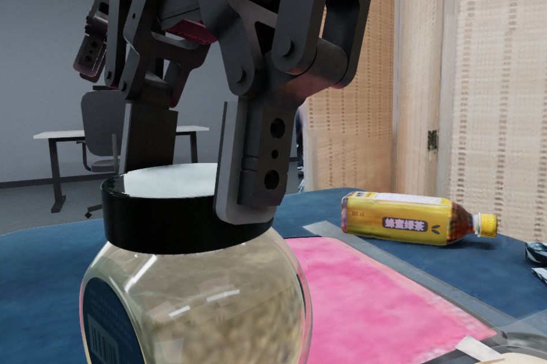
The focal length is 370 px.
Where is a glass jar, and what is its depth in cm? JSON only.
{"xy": [188, 349], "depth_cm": 11.1}
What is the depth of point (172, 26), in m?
0.14
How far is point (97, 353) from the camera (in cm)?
14.3
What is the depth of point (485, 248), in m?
0.51
